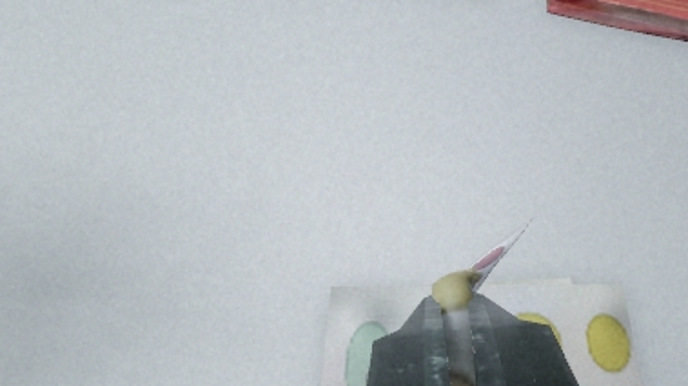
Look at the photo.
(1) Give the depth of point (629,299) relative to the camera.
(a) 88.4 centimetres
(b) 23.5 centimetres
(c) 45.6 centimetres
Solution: b
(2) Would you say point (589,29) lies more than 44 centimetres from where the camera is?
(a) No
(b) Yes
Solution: a
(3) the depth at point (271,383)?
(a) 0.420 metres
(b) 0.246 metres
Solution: b
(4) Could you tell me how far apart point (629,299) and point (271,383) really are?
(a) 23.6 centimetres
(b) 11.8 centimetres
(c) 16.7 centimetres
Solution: c
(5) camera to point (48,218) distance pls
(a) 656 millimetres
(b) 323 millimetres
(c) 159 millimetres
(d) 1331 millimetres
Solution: b
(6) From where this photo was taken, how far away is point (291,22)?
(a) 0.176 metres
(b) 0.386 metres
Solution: b
